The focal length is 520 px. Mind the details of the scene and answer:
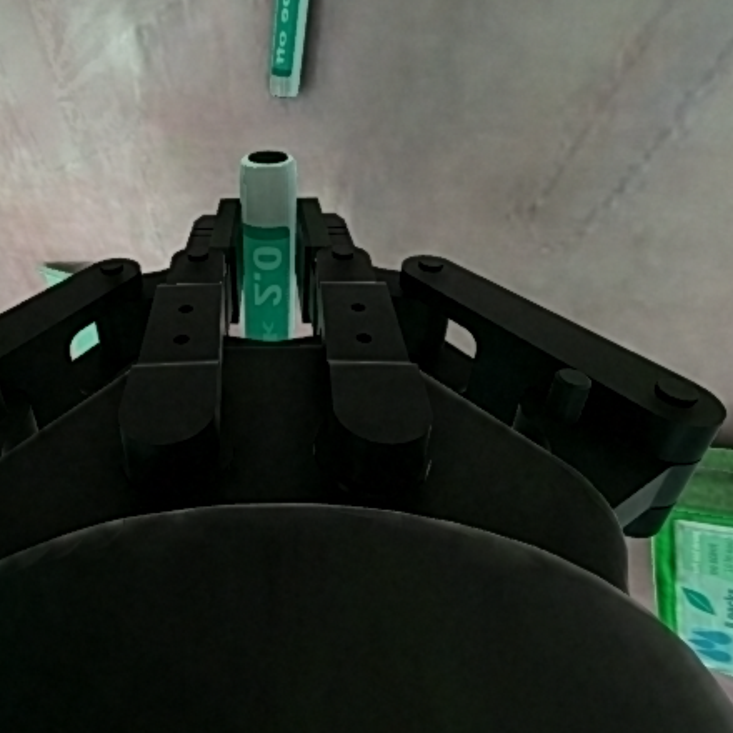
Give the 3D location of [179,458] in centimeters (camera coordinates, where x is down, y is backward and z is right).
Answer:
(1.1, -6.0, -2.2)

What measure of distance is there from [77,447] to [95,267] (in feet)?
0.172

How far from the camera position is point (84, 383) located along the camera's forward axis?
10.2cm

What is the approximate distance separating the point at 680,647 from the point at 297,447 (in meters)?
0.043

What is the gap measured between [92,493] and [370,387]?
3.7 cm

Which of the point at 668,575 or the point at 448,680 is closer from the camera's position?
the point at 448,680

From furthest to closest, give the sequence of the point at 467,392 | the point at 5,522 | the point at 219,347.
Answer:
the point at 467,392 > the point at 219,347 > the point at 5,522

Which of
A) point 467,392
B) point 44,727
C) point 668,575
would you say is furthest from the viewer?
point 668,575

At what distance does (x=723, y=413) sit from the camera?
8.6 cm

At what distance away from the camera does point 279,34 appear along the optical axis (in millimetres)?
253

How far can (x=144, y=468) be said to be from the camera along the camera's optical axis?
60 millimetres

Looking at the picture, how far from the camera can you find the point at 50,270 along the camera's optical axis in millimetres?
439

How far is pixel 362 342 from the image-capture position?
0.278ft

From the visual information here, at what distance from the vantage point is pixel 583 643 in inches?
1.30

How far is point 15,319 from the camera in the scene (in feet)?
0.278

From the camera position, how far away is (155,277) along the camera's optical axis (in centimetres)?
11.1

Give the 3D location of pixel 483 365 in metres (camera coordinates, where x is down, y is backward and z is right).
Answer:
(-0.001, -0.105, 0.020)

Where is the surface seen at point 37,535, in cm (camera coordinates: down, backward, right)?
(1.9, -5.6, -3.7)

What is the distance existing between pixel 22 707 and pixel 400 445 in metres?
0.044

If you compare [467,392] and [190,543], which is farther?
[467,392]

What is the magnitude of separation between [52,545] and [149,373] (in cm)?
3.8

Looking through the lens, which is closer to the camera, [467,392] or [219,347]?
[219,347]

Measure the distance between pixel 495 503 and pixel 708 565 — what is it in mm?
292
